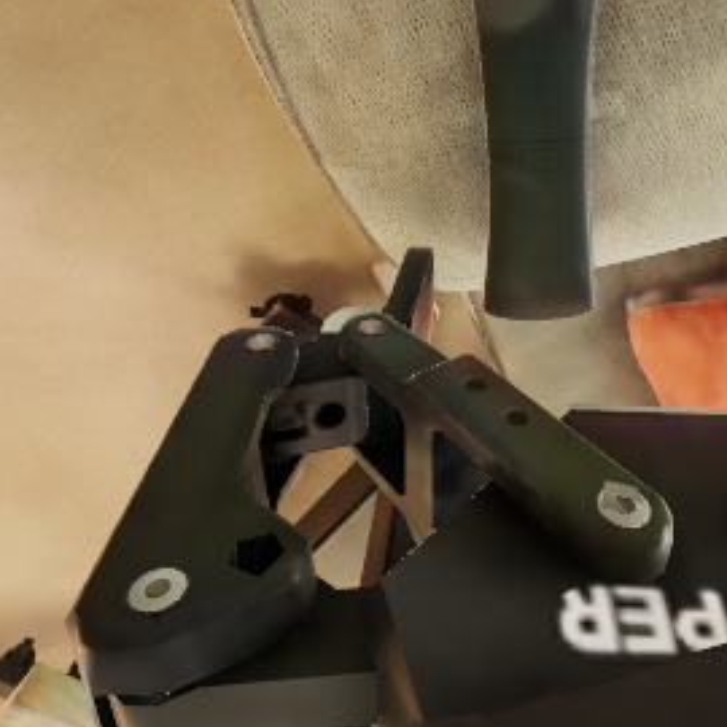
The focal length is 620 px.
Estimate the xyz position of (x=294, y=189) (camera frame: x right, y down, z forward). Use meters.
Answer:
(-0.098, -0.296, 1.013)

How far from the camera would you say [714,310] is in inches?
19.33

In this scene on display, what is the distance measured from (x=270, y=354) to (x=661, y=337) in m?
0.50

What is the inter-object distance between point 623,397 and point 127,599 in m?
0.65

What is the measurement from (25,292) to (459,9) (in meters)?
1.13

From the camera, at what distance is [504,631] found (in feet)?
0.23

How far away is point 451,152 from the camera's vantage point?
283 millimetres

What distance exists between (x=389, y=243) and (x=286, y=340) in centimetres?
24.2

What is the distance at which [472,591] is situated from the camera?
0.241 feet

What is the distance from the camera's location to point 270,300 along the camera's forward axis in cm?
110.2

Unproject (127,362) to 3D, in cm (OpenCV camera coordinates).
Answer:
(-39.6, -3.4, 126.2)

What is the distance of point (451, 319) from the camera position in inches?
43.34

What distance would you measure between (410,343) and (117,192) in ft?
3.53

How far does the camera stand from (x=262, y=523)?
0.08m

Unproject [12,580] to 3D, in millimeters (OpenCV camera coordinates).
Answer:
(-695, 407, 1639)

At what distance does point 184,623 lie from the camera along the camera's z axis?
73mm

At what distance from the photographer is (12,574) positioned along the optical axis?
64.16 inches
